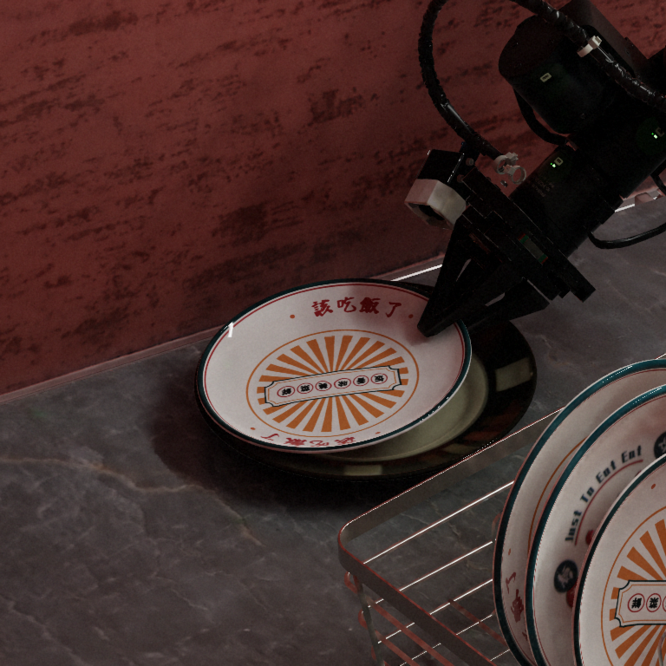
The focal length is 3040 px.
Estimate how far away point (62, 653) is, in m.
1.809
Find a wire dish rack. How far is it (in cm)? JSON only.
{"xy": [489, 454], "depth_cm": 178.3}
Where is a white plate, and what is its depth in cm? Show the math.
Position in the image: (343, 345)
Opposite edges: (197, 388), (470, 343)
Span in the image = √((470 - 197)² + (388 - 343)²) = 277 px
Actual span ≈ 18.0 cm
Distance from the camera = focal length × actual span / span in the image = 3040 × 18.0 / 277 = 197.5 cm
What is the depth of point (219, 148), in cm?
209.8
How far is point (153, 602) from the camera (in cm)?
184.6
